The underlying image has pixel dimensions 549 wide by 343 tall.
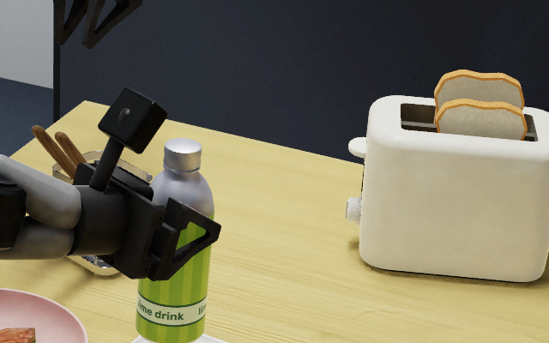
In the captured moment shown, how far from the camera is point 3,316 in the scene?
1375 mm

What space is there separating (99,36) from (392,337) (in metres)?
0.419

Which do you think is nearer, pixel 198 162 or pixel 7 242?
pixel 7 242

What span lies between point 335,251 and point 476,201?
177 millimetres

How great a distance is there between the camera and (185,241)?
1.193 metres

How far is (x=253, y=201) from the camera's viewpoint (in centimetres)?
165.4

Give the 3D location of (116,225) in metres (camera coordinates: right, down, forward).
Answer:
(-0.127, 0.043, 1.128)

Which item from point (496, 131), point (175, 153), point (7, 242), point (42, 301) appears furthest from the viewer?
point (496, 131)

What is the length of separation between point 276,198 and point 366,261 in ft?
0.593

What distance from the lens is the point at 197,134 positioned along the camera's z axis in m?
1.817

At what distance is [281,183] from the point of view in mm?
1703

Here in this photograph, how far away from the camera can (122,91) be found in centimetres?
114.0

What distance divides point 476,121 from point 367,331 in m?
0.251

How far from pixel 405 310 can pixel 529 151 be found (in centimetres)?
20.8

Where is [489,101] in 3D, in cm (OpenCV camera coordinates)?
(22.9, -7.4, 150.2)

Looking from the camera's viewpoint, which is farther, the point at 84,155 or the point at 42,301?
the point at 84,155

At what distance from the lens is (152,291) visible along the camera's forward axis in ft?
3.993

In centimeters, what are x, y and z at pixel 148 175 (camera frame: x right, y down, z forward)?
(-13.2, 0.4, 147.8)

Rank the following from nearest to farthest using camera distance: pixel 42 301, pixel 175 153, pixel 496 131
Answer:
pixel 175 153
pixel 42 301
pixel 496 131

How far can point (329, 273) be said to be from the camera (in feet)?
4.963

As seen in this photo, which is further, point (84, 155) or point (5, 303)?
point (84, 155)

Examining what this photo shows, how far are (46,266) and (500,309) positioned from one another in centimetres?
47.8

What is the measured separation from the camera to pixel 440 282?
1.513 metres
